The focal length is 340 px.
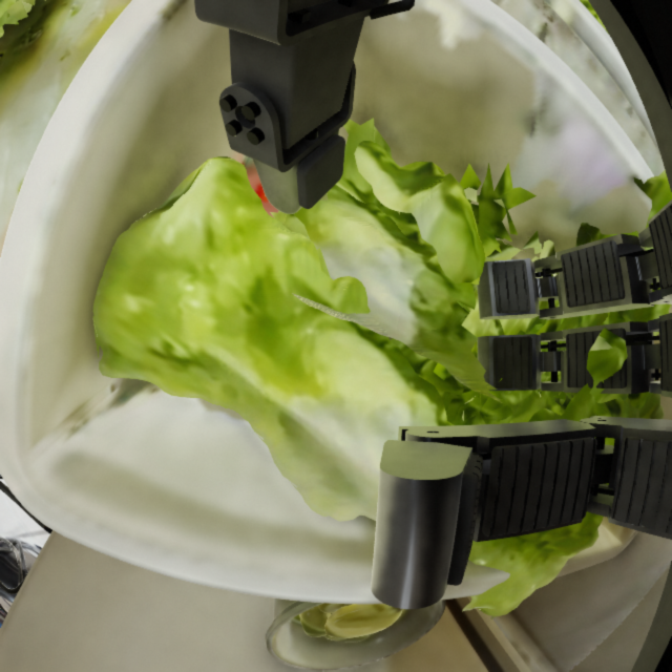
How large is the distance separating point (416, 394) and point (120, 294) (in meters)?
0.09

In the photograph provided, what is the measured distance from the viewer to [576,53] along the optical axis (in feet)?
0.28

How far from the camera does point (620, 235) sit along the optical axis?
3.28 inches

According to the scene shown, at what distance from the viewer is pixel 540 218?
14.0cm

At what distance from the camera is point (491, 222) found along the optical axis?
0.382 ft

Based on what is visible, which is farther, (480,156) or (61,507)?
(480,156)

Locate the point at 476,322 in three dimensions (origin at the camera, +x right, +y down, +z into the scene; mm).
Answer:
(81, -8, 183)

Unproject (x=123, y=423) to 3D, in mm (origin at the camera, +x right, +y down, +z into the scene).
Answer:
(-72, 30, 96)

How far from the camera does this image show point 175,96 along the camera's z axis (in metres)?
0.07

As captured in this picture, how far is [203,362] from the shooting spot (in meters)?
0.11

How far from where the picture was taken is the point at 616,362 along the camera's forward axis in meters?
0.08

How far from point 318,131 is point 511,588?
0.18 metres

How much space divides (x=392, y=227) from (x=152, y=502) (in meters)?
0.13

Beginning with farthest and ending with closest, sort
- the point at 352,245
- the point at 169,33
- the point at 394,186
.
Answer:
1. the point at 352,245
2. the point at 394,186
3. the point at 169,33

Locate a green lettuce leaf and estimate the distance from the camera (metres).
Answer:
[429, 231], 0.092 metres

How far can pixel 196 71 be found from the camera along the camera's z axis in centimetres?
6.6

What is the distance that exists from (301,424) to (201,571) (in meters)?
0.07

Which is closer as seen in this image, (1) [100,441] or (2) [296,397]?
(1) [100,441]
